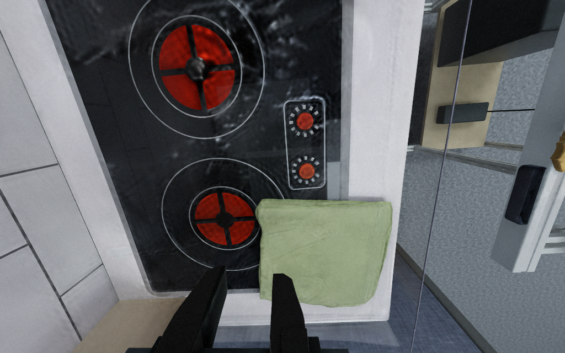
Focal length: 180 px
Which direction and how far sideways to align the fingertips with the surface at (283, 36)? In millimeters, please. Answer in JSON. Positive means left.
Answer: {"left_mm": -21}
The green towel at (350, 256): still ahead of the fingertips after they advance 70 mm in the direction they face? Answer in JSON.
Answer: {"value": false}
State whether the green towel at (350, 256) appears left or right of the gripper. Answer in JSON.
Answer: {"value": "right"}
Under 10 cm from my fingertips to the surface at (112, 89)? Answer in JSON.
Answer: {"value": false}
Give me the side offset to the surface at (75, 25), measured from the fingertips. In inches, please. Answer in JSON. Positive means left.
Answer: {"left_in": 4}
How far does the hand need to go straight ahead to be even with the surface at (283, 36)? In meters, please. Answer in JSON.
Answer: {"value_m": 0.04}
